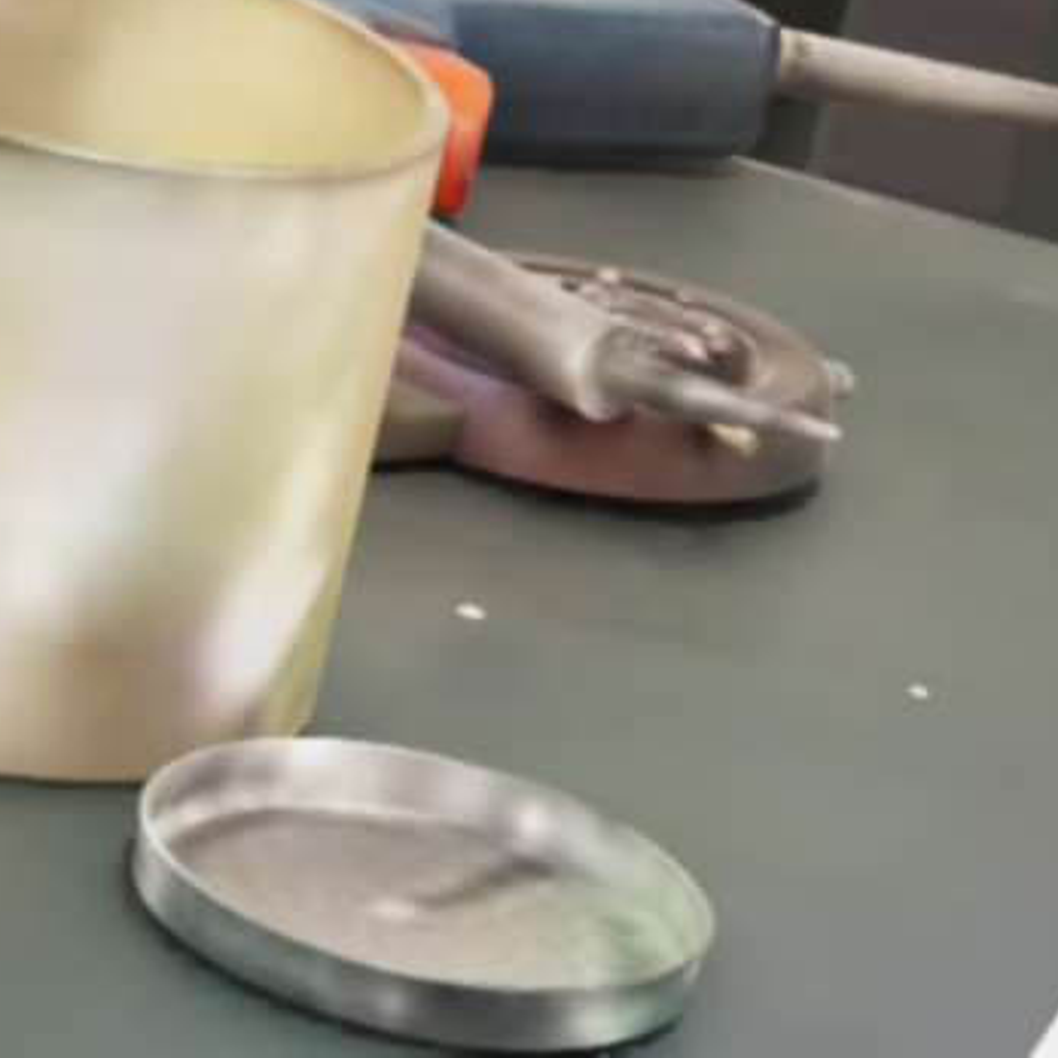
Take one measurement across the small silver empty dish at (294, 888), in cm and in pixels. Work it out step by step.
Physical size ≈ 6.8 cm
Edge pixels: (137, 838), (703, 951)
Size in the image = sqrt((703 - 137)^2 + (951 - 838)^2) = 577 px
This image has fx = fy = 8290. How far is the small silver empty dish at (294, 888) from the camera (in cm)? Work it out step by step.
Depth = focal length * physical size / size in the image = 8290 * 6.8 / 577 = 97.7 cm
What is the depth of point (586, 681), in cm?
102.3
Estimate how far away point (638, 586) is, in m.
1.059
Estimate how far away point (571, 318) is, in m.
1.071
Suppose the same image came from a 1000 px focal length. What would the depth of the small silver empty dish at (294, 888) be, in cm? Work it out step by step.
Depth = focal length * physical size / size in the image = 1000 * 6.8 / 577 = 11.8 cm
